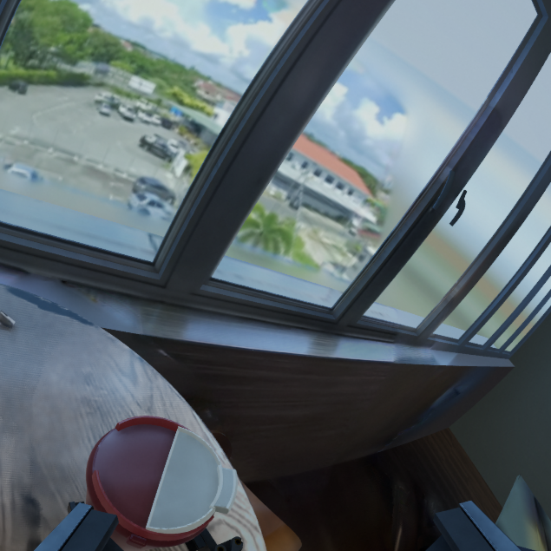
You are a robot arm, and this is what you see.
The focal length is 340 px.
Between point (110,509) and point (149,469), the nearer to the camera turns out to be point (110,509).
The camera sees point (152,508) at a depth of 149 millimeters.
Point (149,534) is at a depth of 134 millimeters.
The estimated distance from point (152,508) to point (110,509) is 24 millimeters.
